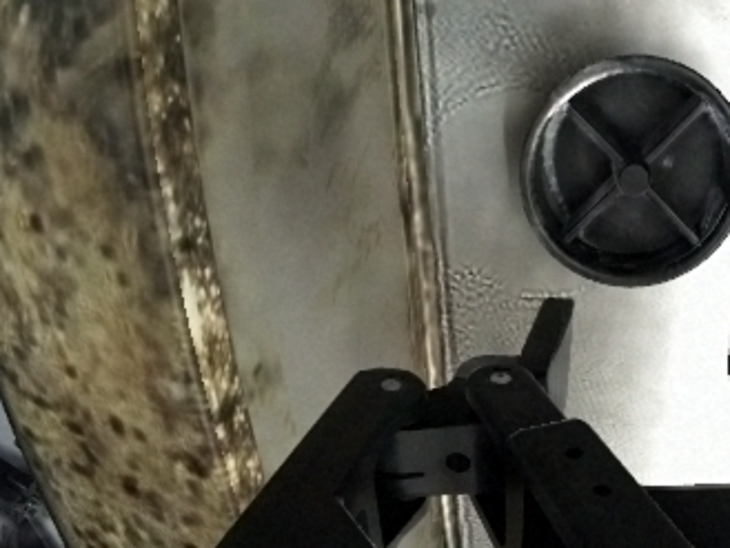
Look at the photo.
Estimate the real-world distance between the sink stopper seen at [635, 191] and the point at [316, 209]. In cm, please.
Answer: 10.8 centimetres.
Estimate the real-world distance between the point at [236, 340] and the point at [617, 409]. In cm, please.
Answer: 19.0 centimetres.
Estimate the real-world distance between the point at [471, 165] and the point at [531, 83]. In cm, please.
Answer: 4.1 centimetres.
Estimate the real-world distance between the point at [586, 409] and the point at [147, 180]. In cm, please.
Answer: 22.9 centimetres.
